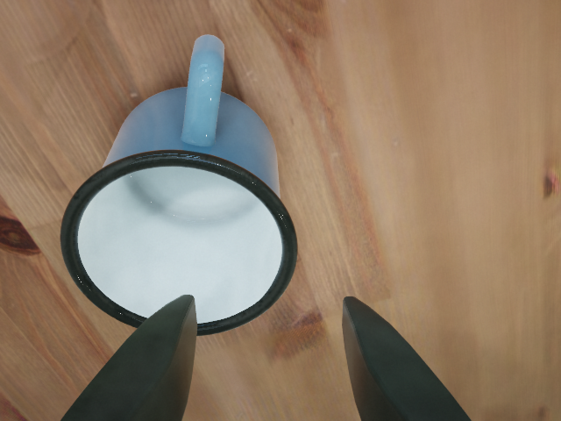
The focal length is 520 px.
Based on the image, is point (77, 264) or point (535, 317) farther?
point (535, 317)

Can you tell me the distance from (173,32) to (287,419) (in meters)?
0.298

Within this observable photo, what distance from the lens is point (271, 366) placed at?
1.201ft

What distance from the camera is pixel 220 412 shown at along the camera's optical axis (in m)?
0.394

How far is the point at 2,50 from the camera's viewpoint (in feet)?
0.770

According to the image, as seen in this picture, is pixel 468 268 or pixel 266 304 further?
pixel 468 268

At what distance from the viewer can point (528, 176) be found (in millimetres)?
286

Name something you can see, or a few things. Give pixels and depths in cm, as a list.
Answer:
- blue mug (209, 185): 27.8 cm

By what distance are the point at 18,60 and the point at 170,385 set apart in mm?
178

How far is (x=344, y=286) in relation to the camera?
0.326 meters

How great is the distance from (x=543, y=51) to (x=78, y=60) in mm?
216

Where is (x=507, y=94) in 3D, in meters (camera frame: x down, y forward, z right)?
(-0.057, 0.258, 0.111)

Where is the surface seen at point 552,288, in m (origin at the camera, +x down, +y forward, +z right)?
(0.050, 0.335, 0.174)

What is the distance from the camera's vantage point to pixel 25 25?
229mm

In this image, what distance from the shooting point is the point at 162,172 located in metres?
0.272

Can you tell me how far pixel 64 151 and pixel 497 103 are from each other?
21.8 cm

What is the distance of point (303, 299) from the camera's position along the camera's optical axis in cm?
33.1

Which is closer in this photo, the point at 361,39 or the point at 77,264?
the point at 77,264
